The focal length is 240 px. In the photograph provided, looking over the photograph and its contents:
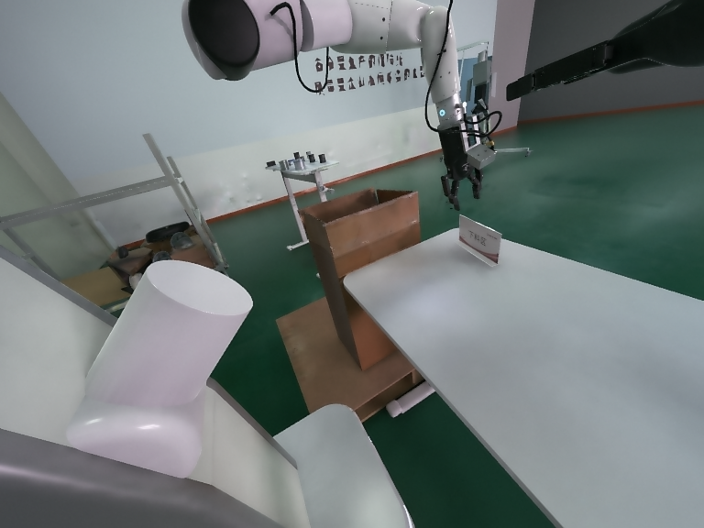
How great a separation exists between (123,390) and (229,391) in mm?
1355

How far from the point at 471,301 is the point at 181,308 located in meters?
0.631

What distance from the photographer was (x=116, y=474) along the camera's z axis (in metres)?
0.232

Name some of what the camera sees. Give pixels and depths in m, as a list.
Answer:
- large cardboard box [343, 227]: 0.785 m

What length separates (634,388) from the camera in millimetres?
392

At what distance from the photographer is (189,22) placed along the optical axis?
326 millimetres

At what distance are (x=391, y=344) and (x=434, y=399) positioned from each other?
1.051ft

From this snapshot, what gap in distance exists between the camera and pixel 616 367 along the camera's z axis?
425mm

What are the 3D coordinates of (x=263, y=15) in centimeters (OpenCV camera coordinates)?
(-13.9, -39.1, 37.0)

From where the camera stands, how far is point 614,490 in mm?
301

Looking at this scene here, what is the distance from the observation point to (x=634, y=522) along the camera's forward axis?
0.908 ft

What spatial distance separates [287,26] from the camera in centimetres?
40.5

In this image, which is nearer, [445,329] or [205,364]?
[205,364]

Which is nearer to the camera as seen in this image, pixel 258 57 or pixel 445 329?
pixel 258 57

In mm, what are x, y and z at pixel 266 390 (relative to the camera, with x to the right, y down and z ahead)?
(-483, 710, 1327)

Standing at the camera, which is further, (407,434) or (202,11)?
(407,434)

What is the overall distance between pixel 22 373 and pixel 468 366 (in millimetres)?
609

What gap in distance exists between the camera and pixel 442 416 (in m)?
1.052
